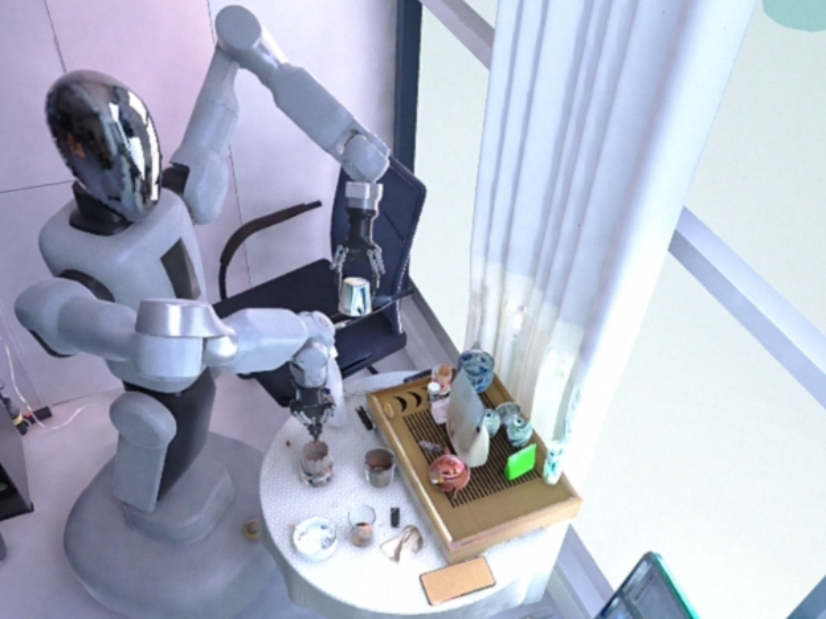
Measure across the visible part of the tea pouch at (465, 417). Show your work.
True size ≈ 21.8 cm
Opposite edges: (460, 370), (471, 466)
Apparent size = √((471 − 460)² + (466 − 370)²) = 97 px
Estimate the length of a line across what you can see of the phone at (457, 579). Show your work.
True size ≈ 15.0 cm
Opposite edges: (423, 591), (490, 569)
Apparent size = √((490 − 423)² + (591 − 569)²) = 71 px
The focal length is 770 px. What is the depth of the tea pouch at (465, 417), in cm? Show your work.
Distance = focal length × true size ÷ apparent size = 770 × 21.8 ÷ 97 = 173.1 cm
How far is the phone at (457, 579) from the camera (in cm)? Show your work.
Distance = focal length × true size ÷ apparent size = 770 × 15.0 ÷ 71 = 162.7 cm
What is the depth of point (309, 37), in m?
2.12
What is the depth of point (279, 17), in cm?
204.8
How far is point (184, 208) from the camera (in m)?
1.44
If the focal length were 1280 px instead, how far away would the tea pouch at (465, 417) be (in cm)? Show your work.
Distance = focal length × true size ÷ apparent size = 1280 × 21.8 ÷ 97 = 287.7 cm
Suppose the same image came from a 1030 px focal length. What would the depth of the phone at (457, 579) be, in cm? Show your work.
Distance = focal length × true size ÷ apparent size = 1030 × 15.0 ÷ 71 = 217.6 cm
